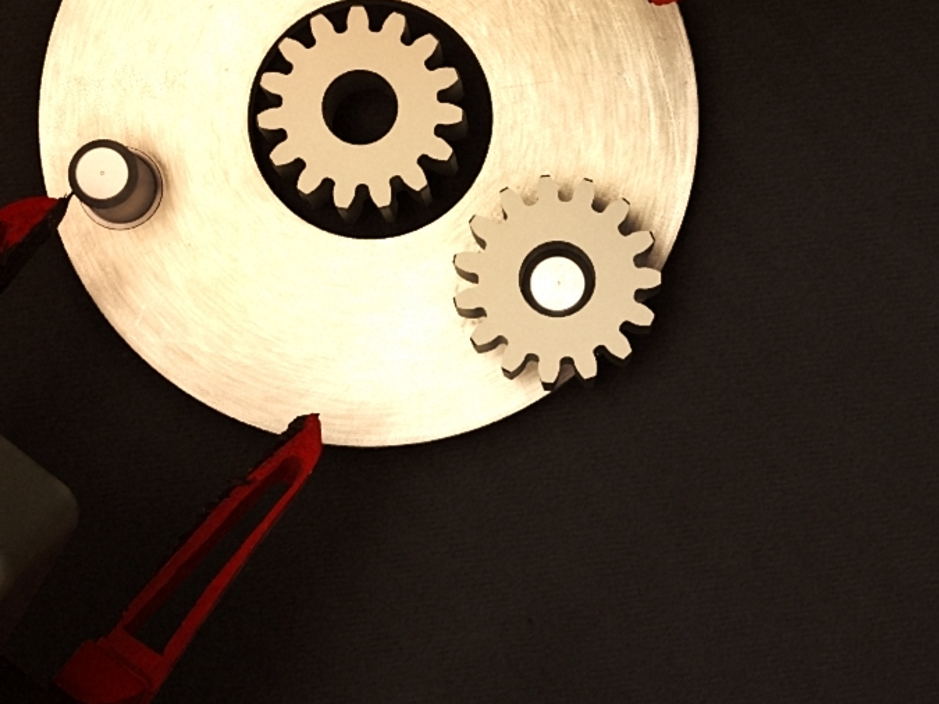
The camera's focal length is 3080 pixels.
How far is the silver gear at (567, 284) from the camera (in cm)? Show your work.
Actual span ~ 4.0 cm
Edges: (459, 251), (650, 310)
Span in pixels = sqrt((650 - 459)**2 + (310 - 251)**2) = 200 px
Depth = focal length * actual span / span in pixels = 3080 * 4.0 / 200 = 61.6 cm
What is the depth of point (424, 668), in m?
0.641
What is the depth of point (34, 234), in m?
0.578
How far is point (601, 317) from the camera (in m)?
0.615
